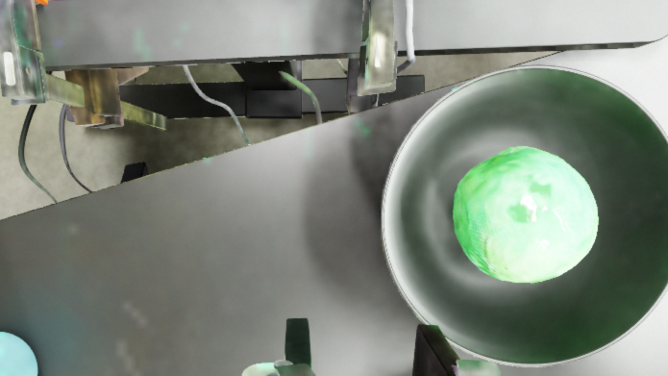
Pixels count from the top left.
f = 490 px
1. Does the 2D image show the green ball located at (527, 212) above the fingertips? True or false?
True
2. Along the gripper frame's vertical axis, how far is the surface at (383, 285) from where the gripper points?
1.5 in down
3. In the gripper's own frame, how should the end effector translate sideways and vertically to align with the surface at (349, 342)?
0.7 in right, then 3.1 in down
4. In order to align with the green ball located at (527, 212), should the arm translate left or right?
Right
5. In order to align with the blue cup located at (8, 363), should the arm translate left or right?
Left
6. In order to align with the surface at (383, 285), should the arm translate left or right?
Right
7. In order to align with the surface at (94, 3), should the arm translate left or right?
Left
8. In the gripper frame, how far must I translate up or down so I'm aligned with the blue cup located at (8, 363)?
3.2 in down
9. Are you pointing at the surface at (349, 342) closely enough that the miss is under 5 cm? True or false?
False
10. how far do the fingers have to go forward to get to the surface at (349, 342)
Around 6.7 in
